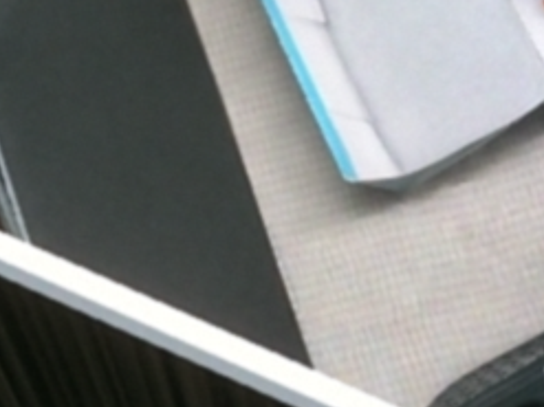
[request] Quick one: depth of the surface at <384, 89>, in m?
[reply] It's 2.50 m away.
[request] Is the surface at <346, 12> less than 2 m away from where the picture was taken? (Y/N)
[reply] N.
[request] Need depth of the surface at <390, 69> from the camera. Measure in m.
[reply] About 2.49 m from the camera.
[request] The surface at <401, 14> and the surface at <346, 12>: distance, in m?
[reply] Roughly 0.06 m.
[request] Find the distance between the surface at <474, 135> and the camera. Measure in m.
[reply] Looks like 2.43 m.
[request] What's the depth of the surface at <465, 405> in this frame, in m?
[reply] Depth: 2.29 m.
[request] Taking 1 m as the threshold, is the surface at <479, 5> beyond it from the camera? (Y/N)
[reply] Y.
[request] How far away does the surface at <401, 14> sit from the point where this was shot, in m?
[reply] 2.50 m.
